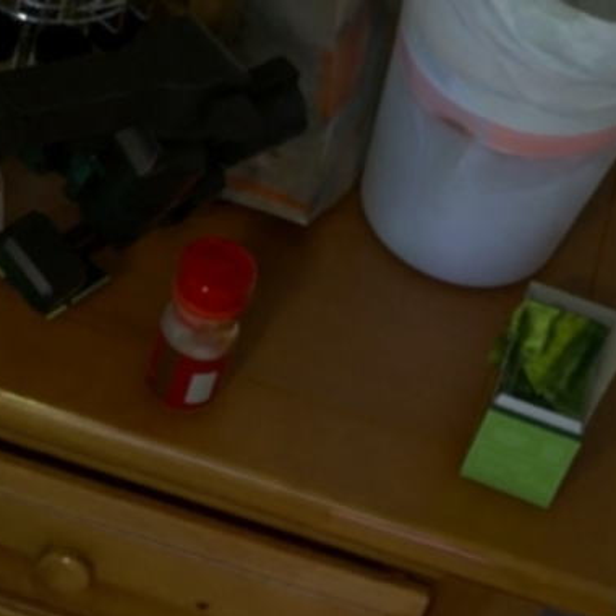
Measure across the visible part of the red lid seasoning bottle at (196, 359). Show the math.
Physical size ≈ 5.3 cm
Edge pixels: (154, 346), (226, 369)
Size in the image = √((226 − 154)² + (369 − 346)²) = 76 px
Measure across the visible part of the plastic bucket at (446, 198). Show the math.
Physical size ≈ 16.3 cm
Edge pixels: (374, 127), (570, 225)
Size in the image = √((570 − 374)² + (225 − 127)²) = 219 px
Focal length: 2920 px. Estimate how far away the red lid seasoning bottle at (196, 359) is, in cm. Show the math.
Depth = focal length × physical size / size in the image = 2920 × 5.3 / 76 = 203.6 cm
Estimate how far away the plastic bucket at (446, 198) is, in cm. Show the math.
Depth = focal length × physical size / size in the image = 2920 × 16.3 / 219 = 217.3 cm
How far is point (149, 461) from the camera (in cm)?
206.9
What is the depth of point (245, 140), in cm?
193.3
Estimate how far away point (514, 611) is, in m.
2.182
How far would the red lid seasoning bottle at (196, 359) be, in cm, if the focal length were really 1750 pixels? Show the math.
Depth = focal length × physical size / size in the image = 1750 × 5.3 / 76 = 122.0 cm
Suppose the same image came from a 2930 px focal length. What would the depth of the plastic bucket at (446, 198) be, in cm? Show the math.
Depth = focal length × physical size / size in the image = 2930 × 16.3 / 219 = 218.1 cm
